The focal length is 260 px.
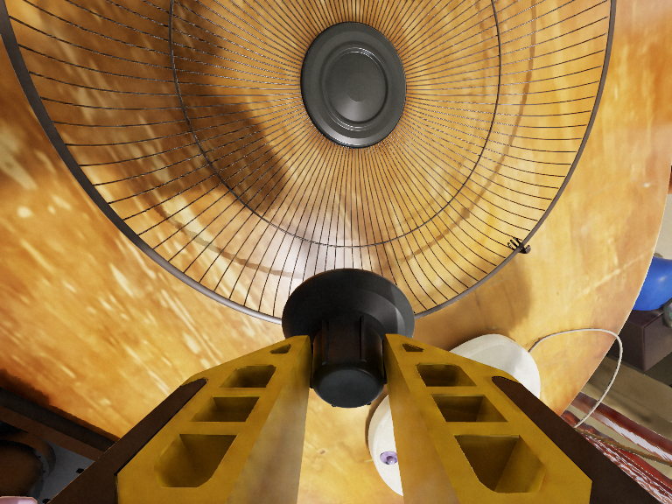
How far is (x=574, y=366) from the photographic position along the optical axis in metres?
0.463

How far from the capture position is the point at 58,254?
22.2 cm

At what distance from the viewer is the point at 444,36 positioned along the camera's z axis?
26.1cm

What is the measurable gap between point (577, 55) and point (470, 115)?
15.5cm

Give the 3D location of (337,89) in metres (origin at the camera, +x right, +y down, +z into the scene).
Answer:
(0.001, -0.149, 0.241)

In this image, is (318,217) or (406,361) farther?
(318,217)

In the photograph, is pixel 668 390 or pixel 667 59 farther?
pixel 668 390

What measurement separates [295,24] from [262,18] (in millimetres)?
27

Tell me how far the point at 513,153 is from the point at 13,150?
0.474 metres

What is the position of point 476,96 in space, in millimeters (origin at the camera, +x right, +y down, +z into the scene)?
(153, -169, 286)

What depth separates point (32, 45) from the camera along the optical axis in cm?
18.7

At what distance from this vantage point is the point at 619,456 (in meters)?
0.625

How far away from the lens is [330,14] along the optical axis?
9.06 inches

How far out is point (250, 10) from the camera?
0.704 feet

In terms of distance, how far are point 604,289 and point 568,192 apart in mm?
202

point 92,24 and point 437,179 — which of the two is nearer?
point 92,24

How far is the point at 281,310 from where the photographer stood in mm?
289

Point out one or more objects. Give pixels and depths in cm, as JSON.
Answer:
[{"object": "black fan hub cap", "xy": [340, 376], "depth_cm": 8.6}]
